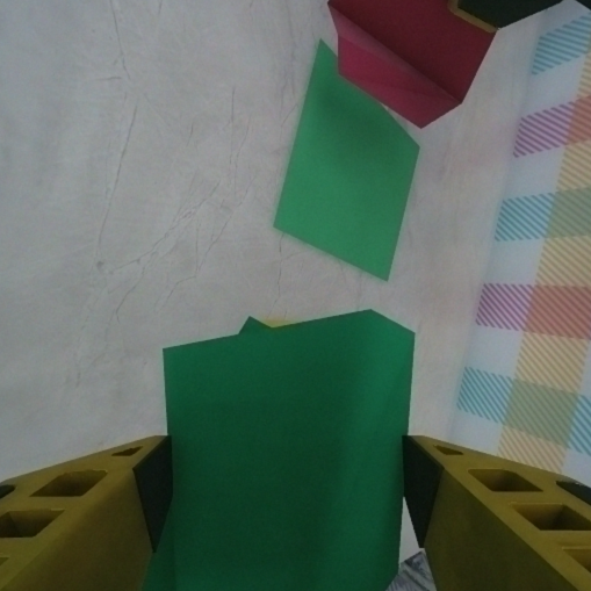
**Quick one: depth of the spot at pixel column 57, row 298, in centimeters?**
I'd estimate 19.5 cm.

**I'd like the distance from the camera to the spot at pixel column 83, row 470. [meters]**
Roughly 0.064 m.

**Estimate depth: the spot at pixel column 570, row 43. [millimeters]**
I'd estimate 610 mm.

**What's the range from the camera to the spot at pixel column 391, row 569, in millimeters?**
It's roughly 81 mm from the lens.

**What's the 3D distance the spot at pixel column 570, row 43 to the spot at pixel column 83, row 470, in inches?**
The distance is about 37.3 in.

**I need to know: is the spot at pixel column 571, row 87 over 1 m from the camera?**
No

